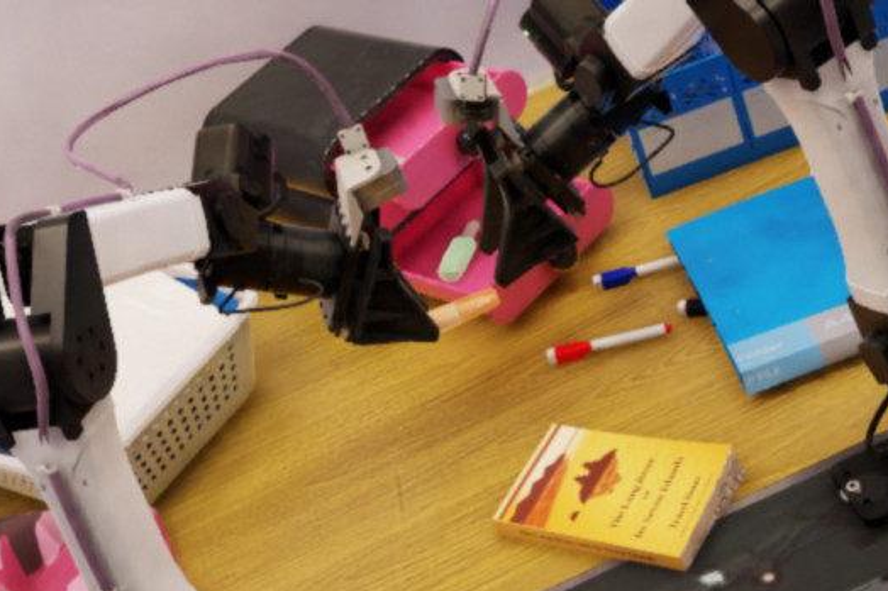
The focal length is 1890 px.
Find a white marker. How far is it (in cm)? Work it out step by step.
Pixel: (597, 342)
Opposite edges: (591, 345), (670, 327)
Span in pixels = √((670 − 591)² + (345 − 327)²) = 81 px
Physical span ≈ 7.1 cm
Distance from the camera = focal length × physical span / span in pixels = 1890 × 7.1 / 81 = 165.7 cm
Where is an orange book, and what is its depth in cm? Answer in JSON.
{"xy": [607, 497], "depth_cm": 148.4}
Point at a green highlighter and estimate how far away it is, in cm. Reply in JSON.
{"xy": [466, 243], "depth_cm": 180.1}
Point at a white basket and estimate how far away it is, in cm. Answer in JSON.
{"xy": [243, 344], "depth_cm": 174.1}
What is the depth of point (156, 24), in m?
1.917
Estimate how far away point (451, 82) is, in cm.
152.1
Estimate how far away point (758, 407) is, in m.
1.533
